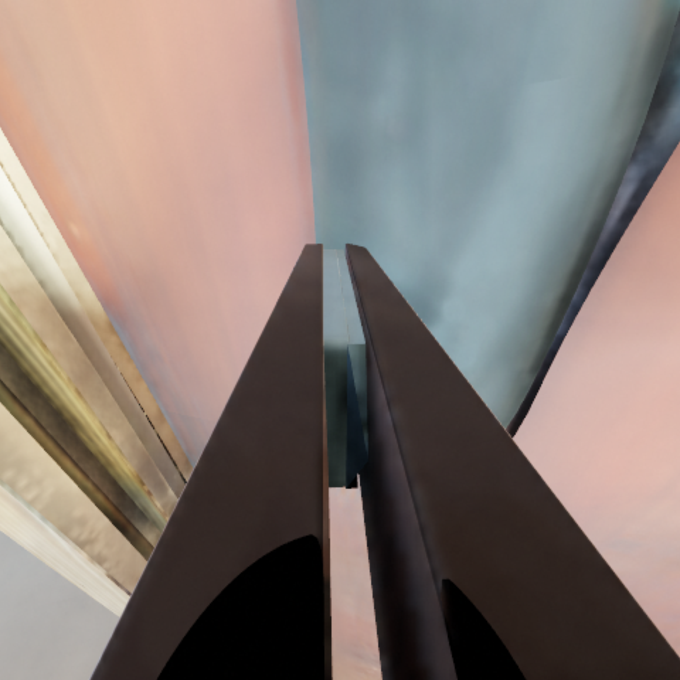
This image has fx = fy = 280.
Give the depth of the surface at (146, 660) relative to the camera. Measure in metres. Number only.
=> 0.012
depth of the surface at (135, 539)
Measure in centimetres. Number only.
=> 14.5
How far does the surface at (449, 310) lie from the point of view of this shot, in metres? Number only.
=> 0.054
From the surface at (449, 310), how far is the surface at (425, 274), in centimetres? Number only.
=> 0.9
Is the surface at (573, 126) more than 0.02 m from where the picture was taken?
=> yes
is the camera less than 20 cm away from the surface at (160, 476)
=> yes
